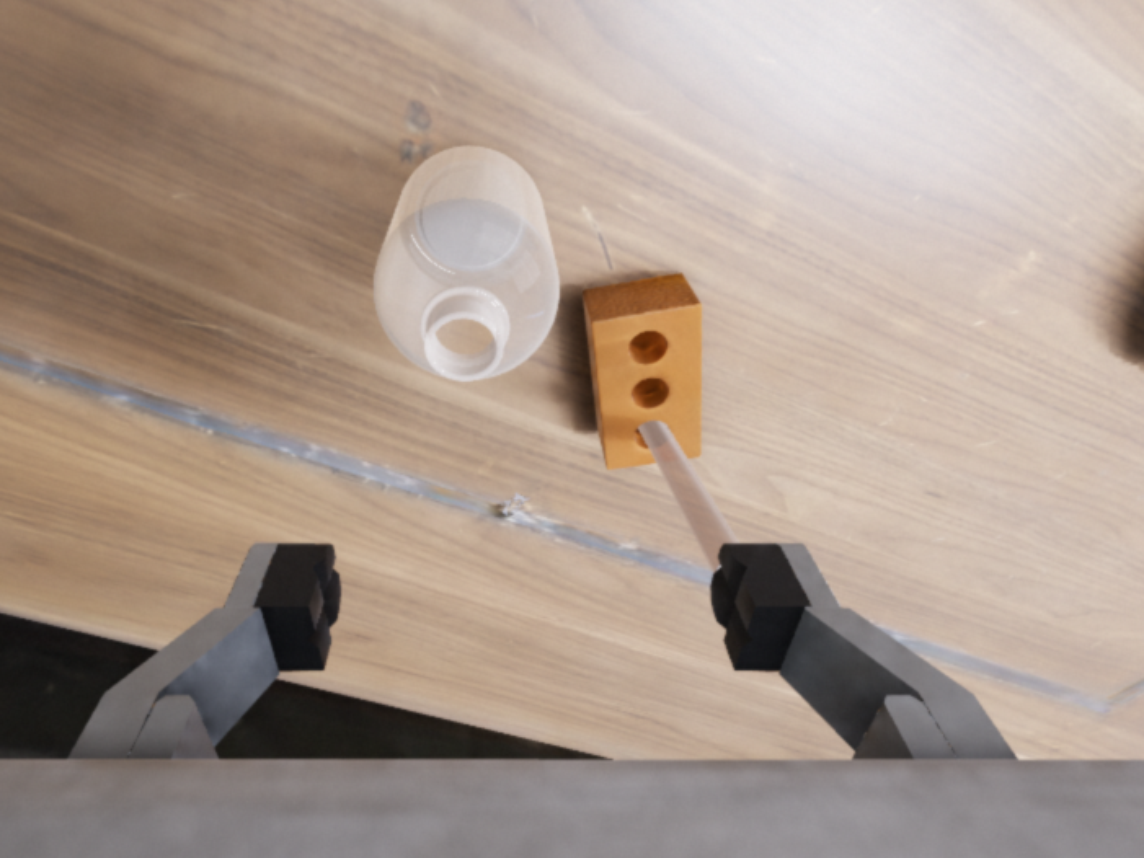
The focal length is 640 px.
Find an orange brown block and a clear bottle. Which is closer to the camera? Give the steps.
Orange brown block: at (640, 346), depth: about 34.5 cm
Clear bottle: at (459, 302), depth: about 21.4 cm
Depths: 21.4 < 34.5
Closer: clear bottle
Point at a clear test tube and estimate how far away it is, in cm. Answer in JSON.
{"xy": [707, 534], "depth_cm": 26.8}
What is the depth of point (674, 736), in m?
0.62
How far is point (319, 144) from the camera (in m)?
0.30
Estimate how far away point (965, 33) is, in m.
0.28
